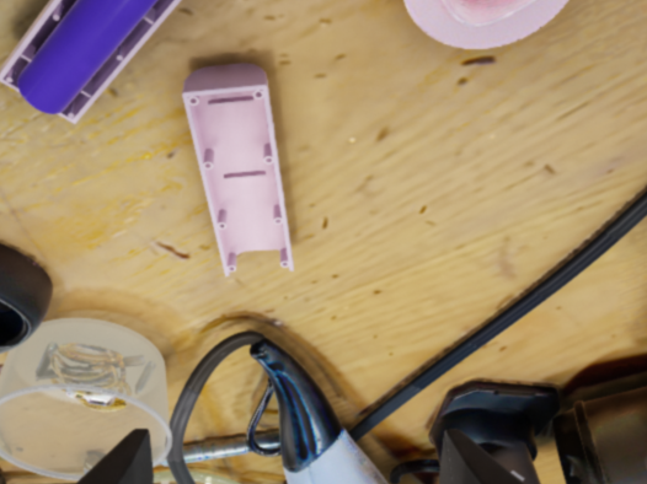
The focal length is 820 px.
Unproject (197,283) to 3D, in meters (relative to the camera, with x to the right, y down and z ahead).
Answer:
(-0.045, 0.015, 0.295)

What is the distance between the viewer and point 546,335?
32.9 cm

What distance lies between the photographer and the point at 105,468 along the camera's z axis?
13.2 centimetres

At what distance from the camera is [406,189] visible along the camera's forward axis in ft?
0.874

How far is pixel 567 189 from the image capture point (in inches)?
10.63

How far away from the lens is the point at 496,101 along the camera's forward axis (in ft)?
0.794

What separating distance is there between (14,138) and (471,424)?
0.728ft

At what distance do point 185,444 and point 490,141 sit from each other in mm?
209

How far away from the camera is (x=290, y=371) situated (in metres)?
0.310

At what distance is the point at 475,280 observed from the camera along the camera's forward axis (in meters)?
0.301

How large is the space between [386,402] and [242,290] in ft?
0.301

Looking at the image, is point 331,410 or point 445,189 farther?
point 331,410

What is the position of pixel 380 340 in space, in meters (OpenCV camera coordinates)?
(0.022, 0.039, 0.326)

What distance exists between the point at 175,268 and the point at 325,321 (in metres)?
0.063

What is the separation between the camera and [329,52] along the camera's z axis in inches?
8.91

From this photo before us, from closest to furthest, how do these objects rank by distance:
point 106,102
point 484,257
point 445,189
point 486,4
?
point 486,4
point 106,102
point 445,189
point 484,257
